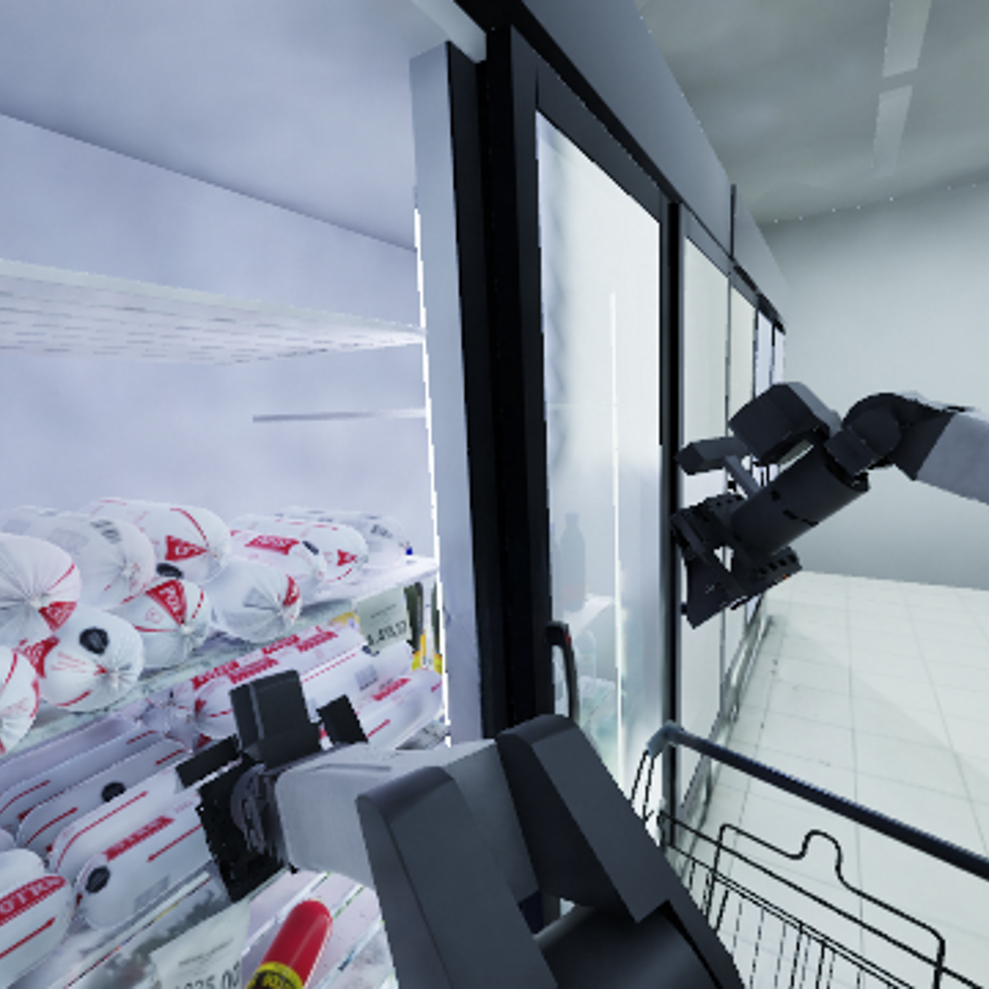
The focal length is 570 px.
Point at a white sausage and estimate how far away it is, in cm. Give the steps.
Position in the image: (168, 855)
Opposite edges: (118, 841), (159, 896)
Span in pixels = sqrt((159 - 118)^2 + (896 - 841)^2) = 69 px
Actual span: about 6.2 cm
Depth = focal length * actual span / span in pixels = 570 * 6.2 / 69 = 51.2 cm
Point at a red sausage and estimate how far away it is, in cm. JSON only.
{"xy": [287, 954], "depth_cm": 67.7}
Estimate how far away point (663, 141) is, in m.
1.152
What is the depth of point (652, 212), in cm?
114.0
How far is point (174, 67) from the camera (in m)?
0.679
